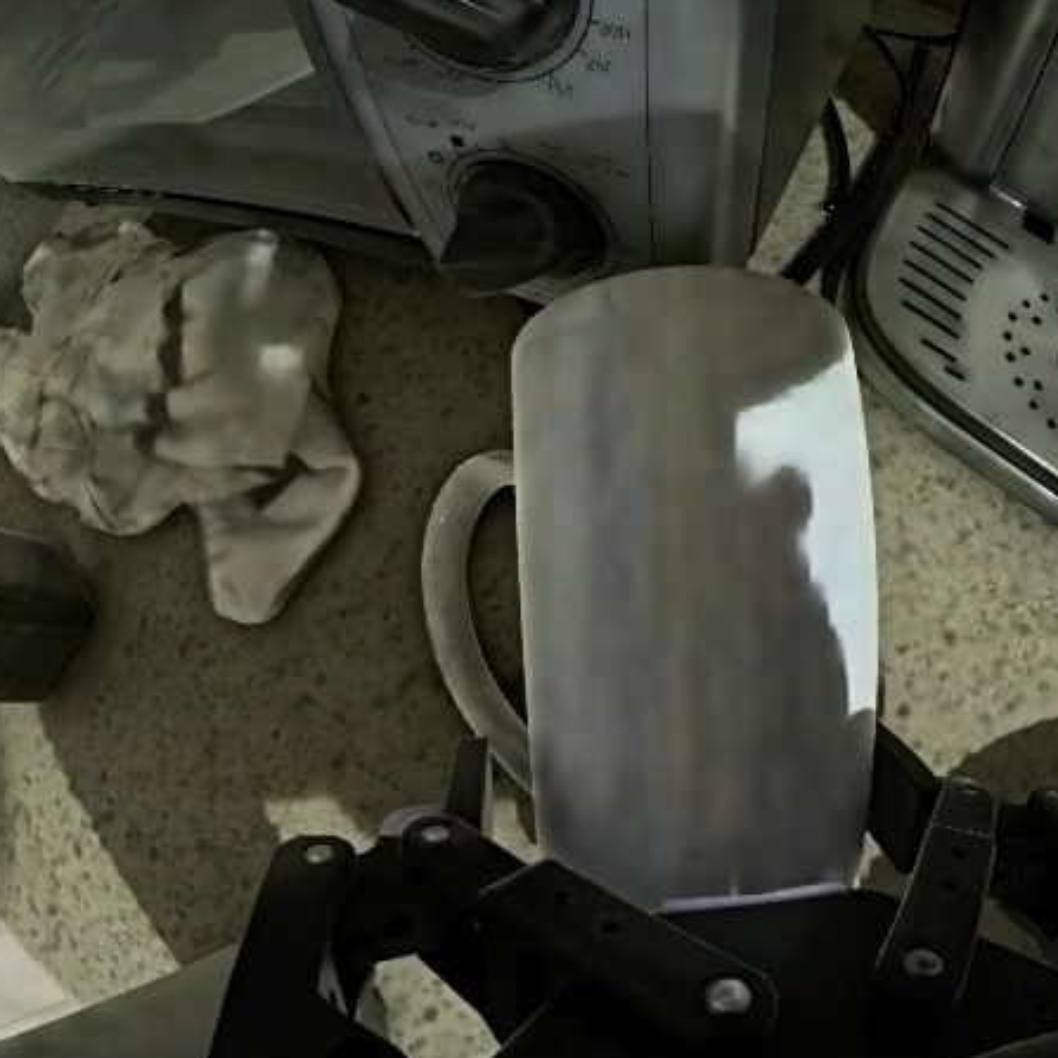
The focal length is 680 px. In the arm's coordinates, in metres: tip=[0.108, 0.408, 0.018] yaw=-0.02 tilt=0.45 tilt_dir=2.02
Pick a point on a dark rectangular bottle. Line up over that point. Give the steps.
Dark rectangular bottle: pixel (5, 621)
Spot straight below the gripper: (666, 739)
Error right in the image ≈ -0.221 m
Error up in the image ≈ 0.041 m
Image right, in the arm's axes = (cos(yaw), sin(yaw)) = (cos(-0.02), sin(-0.02)) = (1.000, -0.020)
Image up, in the arm's axes = (-sin(yaw), cos(yaw)) = (0.020, 1.000)
Move = error right × image right + error up × image up = -0.221 × (1.000, -0.020) + 0.041 × (0.020, 1.000) = (-0.220, 0.045) m
New position = tip + move = (0.108, 0.408) + (-0.220, 0.045) = (-0.112, 0.453) m
Length of the move = √((-0.220)² + 0.045²) = 0.225 m
Lined up before the move (within 0.02 m)? 0.225 ≥ 0.02, so no
